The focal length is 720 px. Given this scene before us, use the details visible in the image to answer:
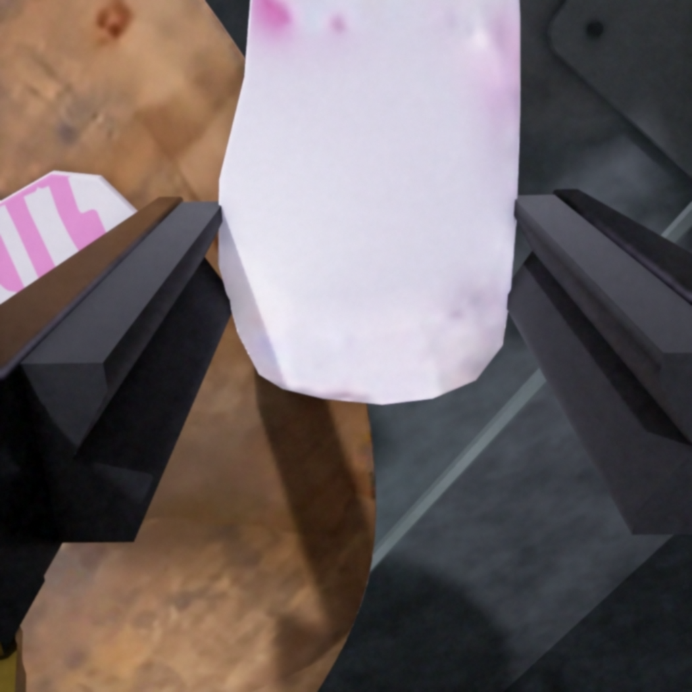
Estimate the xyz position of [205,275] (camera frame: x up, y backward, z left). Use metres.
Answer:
(0.012, -0.125, 0.025)

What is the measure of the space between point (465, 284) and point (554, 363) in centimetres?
3.2

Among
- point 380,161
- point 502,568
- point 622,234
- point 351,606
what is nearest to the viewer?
point 622,234

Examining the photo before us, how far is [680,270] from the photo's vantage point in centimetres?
8.2

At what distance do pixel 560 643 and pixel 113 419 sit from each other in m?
1.343

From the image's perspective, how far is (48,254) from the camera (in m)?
0.158

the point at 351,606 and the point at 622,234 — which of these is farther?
the point at 351,606

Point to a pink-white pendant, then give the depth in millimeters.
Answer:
(365, 139), 118 millimeters

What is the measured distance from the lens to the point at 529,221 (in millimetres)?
112

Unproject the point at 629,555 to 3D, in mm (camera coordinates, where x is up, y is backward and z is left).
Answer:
(-348, -1186, -470)

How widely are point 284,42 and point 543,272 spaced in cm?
5.6

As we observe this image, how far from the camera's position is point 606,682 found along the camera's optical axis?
4.244ft

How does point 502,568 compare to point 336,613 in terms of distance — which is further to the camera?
point 502,568

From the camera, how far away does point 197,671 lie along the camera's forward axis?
209 mm

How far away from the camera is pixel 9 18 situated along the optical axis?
0.142m

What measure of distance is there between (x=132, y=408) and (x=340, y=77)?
0.064 m

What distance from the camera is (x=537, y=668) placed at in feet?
4.177

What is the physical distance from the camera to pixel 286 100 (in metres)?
0.115
